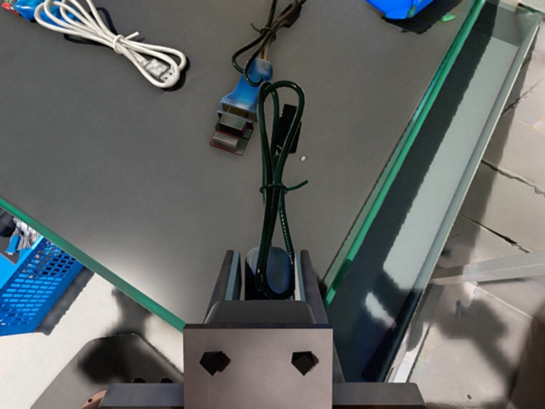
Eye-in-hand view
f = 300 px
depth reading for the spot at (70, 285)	1070 mm
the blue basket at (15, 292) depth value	868 mm
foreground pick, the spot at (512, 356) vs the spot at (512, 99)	the spot at (512, 99)
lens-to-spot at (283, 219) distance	159 mm
